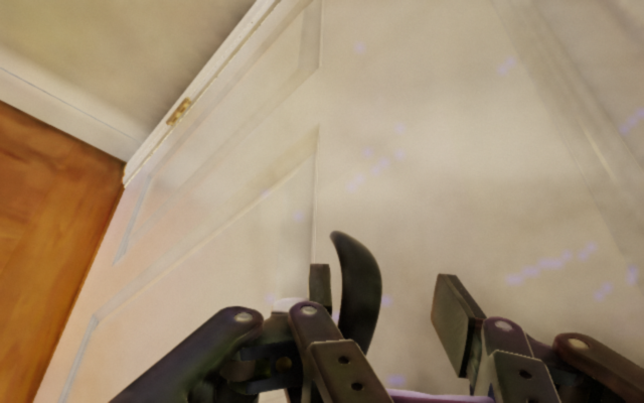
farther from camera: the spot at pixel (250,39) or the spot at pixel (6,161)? the spot at pixel (6,161)
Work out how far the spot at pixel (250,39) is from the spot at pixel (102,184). 626 mm
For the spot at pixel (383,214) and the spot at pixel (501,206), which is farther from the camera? the spot at pixel (383,214)
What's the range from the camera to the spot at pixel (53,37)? 904 mm
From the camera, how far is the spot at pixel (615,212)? 162 mm
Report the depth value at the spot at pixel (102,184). 1121 mm
